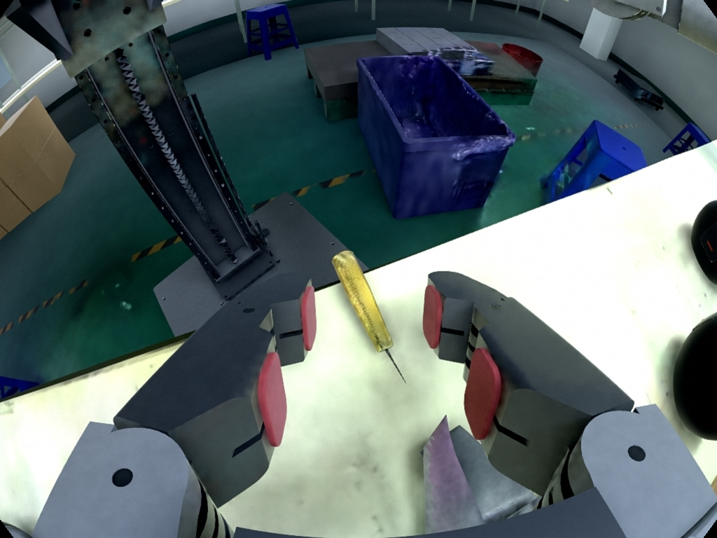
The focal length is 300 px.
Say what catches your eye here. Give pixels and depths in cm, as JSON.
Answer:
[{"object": "dark blue bin", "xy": [467, 148], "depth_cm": 104.9}, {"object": "yellow handled awl", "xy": [341, 263], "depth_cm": 22.1}]

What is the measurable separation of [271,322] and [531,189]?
5.786 feet

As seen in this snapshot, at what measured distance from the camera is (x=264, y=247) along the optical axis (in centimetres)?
80.7

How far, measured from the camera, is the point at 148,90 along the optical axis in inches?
12.75

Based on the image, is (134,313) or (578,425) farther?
(134,313)

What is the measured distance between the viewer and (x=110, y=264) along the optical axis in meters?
1.268

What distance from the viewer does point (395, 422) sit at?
18.4 cm

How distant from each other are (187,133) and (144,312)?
42.66 inches

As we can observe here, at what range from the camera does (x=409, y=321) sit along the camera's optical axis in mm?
219

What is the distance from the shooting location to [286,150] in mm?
1626

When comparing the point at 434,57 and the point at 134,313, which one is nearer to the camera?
the point at 134,313

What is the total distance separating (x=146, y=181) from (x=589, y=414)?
22.26 inches

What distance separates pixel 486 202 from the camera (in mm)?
1428

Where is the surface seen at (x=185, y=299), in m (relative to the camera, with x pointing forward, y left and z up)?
(0.730, 0.475, -0.083)

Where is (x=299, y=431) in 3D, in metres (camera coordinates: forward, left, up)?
(0.180, 0.040, -0.110)

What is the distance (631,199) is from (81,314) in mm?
2071

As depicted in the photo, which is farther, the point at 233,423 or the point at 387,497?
the point at 387,497

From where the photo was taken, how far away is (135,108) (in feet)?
1.076
